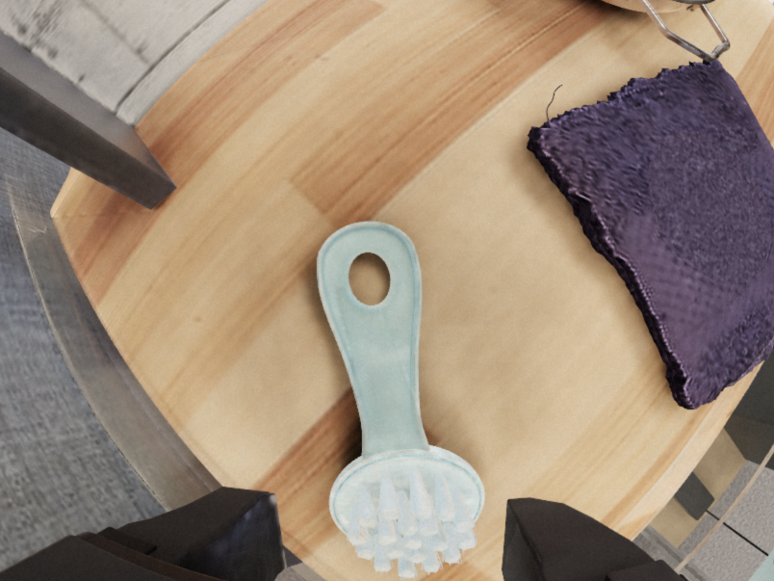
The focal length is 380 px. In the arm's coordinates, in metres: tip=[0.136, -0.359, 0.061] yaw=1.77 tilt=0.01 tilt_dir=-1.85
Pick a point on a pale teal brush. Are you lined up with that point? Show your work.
Pale teal brush: pixel (438, 492)
Going straight down, the gripper lands at: (395, 506)
Gap right in the image ≈ 0.012 m
Gap up in the image ≈ 0.007 m
Image right, in the arm's axes = (cos(yaw), sin(yaw)) = (cos(1.77), sin(1.77)) = (-0.198, 0.980)
Image up, in the arm's axes = (-sin(yaw), cos(yaw)) = (-0.980, -0.198)
Move = gap right * image right + gap up * image up = 0.012 * (-0.198, 0.980) + 0.007 * (-0.980, -0.198) = (-0.009, 0.010) m
Target = tip + move = (0.136, -0.359) + (-0.009, 0.010) = (0.127, -0.349) m
Length of the move = sqrt((-0.009)^2 + 0.010^2) = 0.013 m
Lined up (within 0.02 m)? 0.013 < 0.02, so yes
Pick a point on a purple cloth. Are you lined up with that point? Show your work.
Purple cloth: pixel (683, 184)
Going straight down, the gripper lands at: (395, 506)
Gap right in the image ≈ 0.091 m
Gap up in the image ≈ 0.093 m
Image right, in the arm's axes = (cos(yaw), sin(yaw)) = (cos(1.77), sin(1.77)) = (-0.198, 0.980)
Image up, in the arm's axes = (-sin(yaw), cos(yaw)) = (-0.980, -0.198)
Move = gap right * image right + gap up * image up = 0.091 * (-0.198, 0.980) + 0.093 * (-0.980, -0.198) = (-0.109, 0.071) m
Target = tip + move = (0.136, -0.359) + (-0.109, 0.071) = (0.027, -0.288) m
Length of the move = sqrt((-0.109)^2 + 0.071^2) = 0.130 m
Lined up (within 0.02 m)? 0.130 >= 0.02, so no
